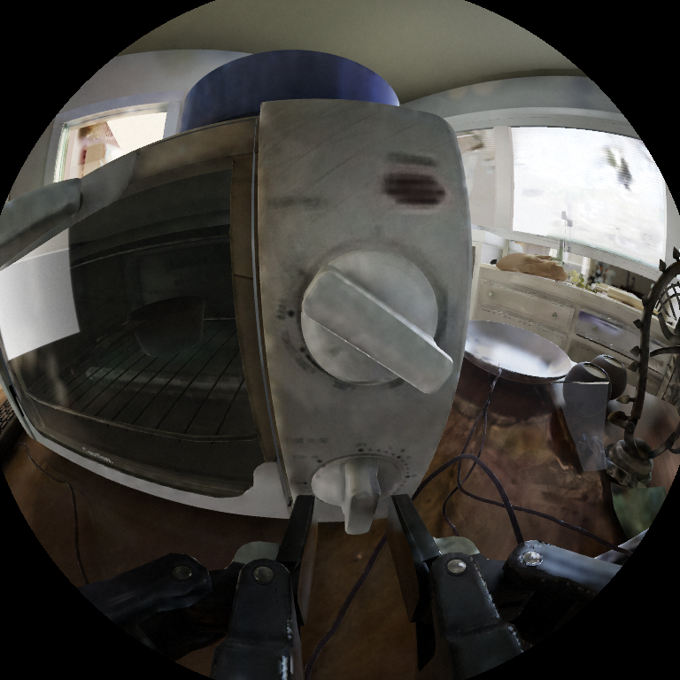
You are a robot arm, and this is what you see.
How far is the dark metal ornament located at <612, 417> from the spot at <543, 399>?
12.7 centimeters
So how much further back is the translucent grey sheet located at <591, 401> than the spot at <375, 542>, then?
2.6 centimeters
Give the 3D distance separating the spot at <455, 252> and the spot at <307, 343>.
4.8 centimeters
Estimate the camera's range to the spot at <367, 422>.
8.2 centimeters
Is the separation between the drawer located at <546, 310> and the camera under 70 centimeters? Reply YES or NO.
NO
